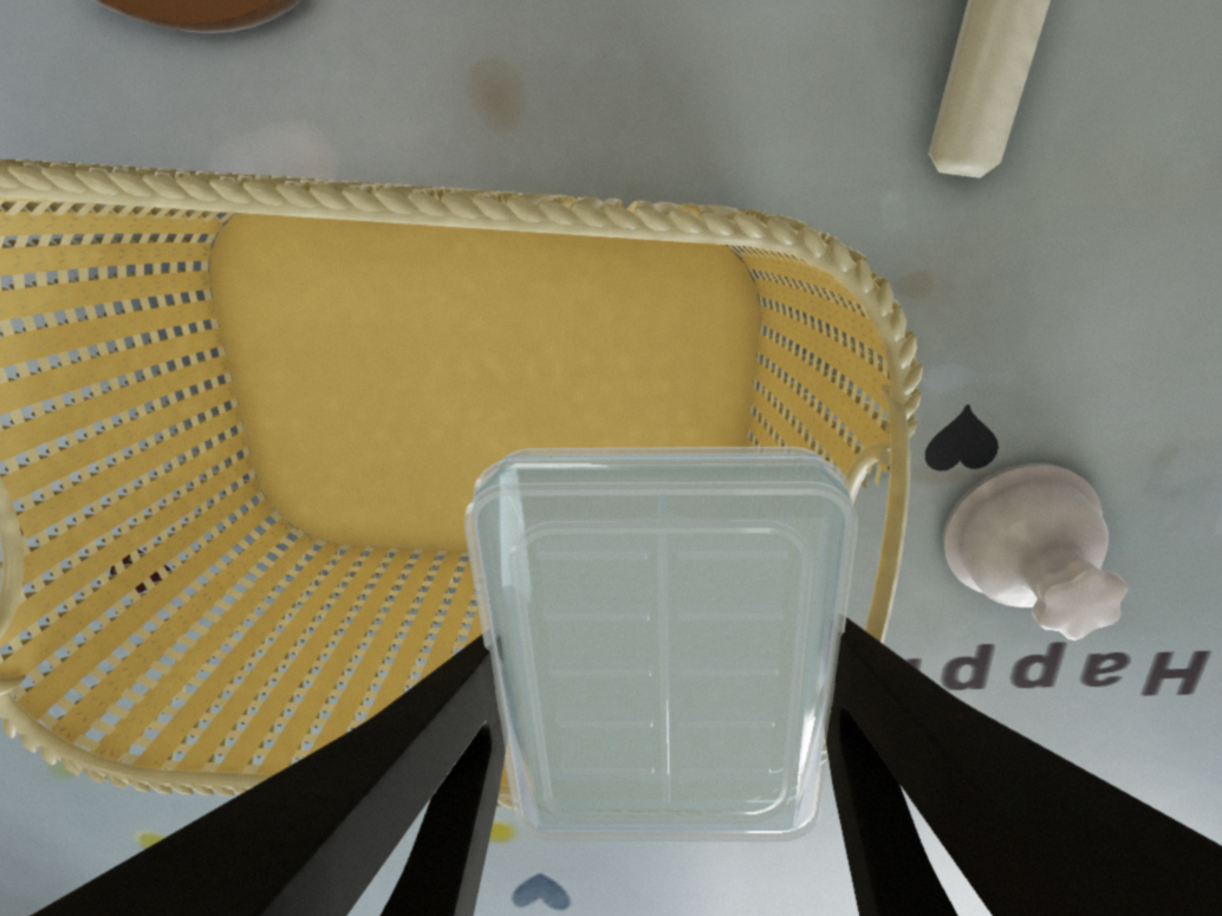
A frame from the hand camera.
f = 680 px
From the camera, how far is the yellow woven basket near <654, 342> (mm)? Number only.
206
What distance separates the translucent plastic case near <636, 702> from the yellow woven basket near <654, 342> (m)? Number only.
0.127
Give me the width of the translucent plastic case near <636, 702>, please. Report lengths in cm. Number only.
5.3
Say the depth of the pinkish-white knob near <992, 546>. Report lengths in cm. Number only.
21.9
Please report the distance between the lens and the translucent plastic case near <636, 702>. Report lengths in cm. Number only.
10.3
